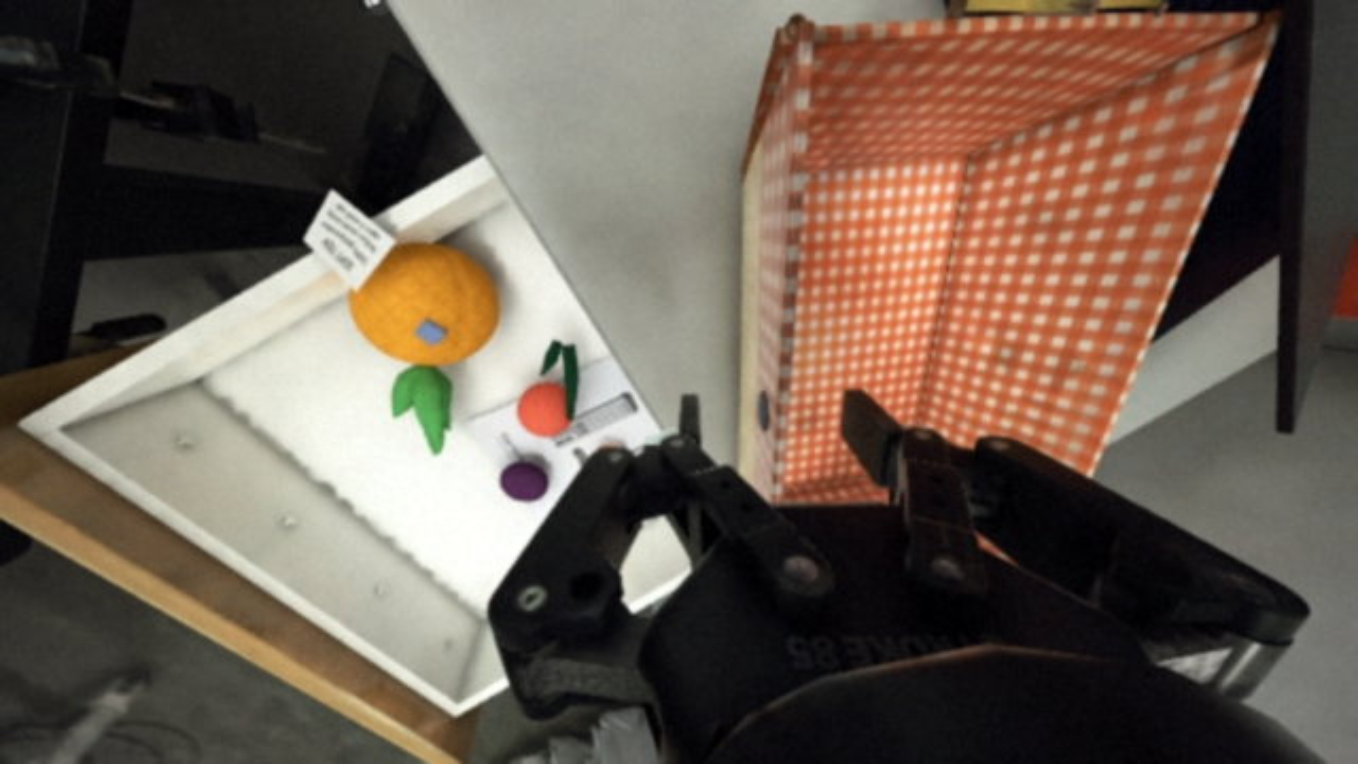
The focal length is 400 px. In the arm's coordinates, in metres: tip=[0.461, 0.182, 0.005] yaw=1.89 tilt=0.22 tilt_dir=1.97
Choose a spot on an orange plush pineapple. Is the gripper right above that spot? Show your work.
Orange plush pineapple: at (419, 315)
Spot straight below the gripper: (711, 353)
Gap right in the image ≈ -0.186 m
Gap up in the image ≈ 0.027 m
Image right, in the arm's axes = (cos(yaw), sin(yaw)) = (cos(1.89), sin(1.89)) = (-0.314, 0.949)
Image up, in the arm's axes = (-sin(yaw), cos(yaw)) = (-0.949, -0.314)
Move = gap right × image right + gap up × image up = -0.186 × (-0.314, 0.949) + 0.027 × (-0.949, -0.314) = (0.033, -0.185) m
Target = tip + move = (0.461, 0.182) + (0.033, -0.185) = (0.494, -0.003) m
Distance to move = √(0.033² + (-0.185)²) = 0.188 m
Lined up (within 0.02 m)? 0.188 ≥ 0.02, so no
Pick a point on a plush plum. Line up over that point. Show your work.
Plush plum: at (523, 487)
Spot straight below the gripper: (711, 353)
Gap right in the image ≈ -0.158 m
Gap up in the image ≈ -0.154 m
Image right, in the arm's axes = (cos(yaw), sin(yaw)) = (cos(1.89), sin(1.89)) = (-0.314, 0.949)
Image up, in the arm's axes = (-sin(yaw), cos(yaw)) = (-0.949, -0.314)
Move = gap right × image right + gap up × image up = -0.158 × (-0.314, 0.949) + (-0.154) × (-0.949, -0.314) = (0.196, -0.102) m
Target = tip + move = (0.461, 0.182) + (0.196, -0.102) = (0.657, 0.080) m
Distance to move = √(0.196² + (-0.102)²) = 0.221 m
Lined up before the move (within 0.02 m)? 0.221 ≥ 0.02, so no
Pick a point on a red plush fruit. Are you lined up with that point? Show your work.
Red plush fruit: at (552, 400)
Spot straight below the gripper: (711, 353)
Gap right in the image ≈ -0.116 m
Gap up in the image ≈ -0.065 m
Image right, in the arm's axes = (cos(yaw), sin(yaw)) = (cos(1.89), sin(1.89)) = (-0.314, 0.949)
Image up, in the arm's axes = (-sin(yaw), cos(yaw)) = (-0.949, -0.314)
Move = gap right × image right + gap up × image up = -0.116 × (-0.314, 0.949) + (-0.065) × (-0.949, -0.314) = (0.098, -0.090) m
Target = tip + move = (0.461, 0.182) + (0.098, -0.090) = (0.559, 0.092) m
Distance to move = √(0.098² + (-0.090)²) = 0.133 m
Lined up (within 0.02 m)? 0.133 ≥ 0.02, so no
